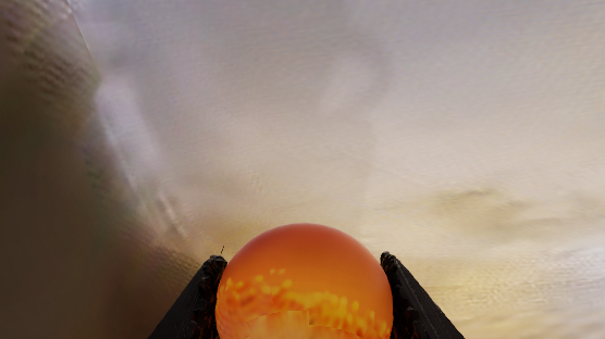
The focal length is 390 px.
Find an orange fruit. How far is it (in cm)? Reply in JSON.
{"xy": [288, 279], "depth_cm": 8.2}
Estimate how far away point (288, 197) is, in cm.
17.5
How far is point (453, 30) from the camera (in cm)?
12.7
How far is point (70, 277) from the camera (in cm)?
12.6
